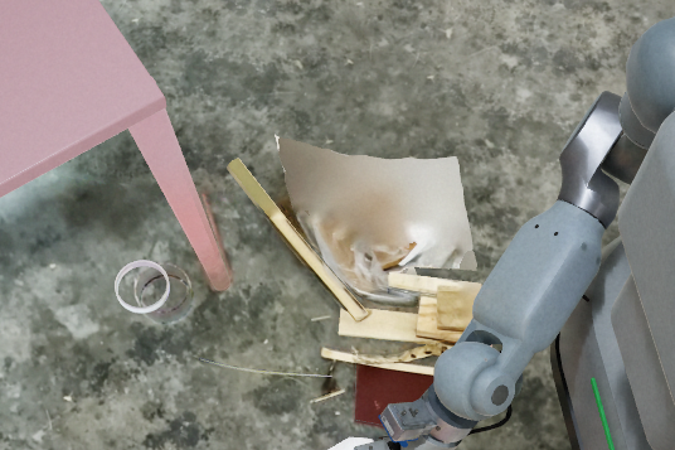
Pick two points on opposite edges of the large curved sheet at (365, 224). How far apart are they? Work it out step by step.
Physical size: about 28.1 cm
Edge pixels: (294, 216), (471, 237)
Size in pixels = sqrt((471 - 294)^2 + (237 - 216)^2) = 178 px
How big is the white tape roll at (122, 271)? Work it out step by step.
Physical size: about 8.4 cm
Edge pixels: (118, 298), (165, 274)
Size in pixels = sqrt((165 - 118)^2 + (298 - 274)^2) = 53 px
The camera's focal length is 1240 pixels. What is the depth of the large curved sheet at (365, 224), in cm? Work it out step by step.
Depth = focal length * physical size / size in pixels = 1240 * 28.1 / 178 = 195.8 cm
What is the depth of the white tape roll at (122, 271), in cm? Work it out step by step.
Depth = focal length * physical size / size in pixels = 1240 * 8.4 / 53 = 196.5 cm
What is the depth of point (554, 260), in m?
1.50
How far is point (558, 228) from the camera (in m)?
1.52
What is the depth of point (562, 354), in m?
1.74
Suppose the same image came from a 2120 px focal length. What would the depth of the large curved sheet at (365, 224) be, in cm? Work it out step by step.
Depth = focal length * physical size / size in pixels = 2120 * 28.1 / 178 = 334.7 cm
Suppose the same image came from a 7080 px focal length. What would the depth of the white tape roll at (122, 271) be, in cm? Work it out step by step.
Depth = focal length * physical size / size in pixels = 7080 * 8.4 / 53 = 1122.1 cm
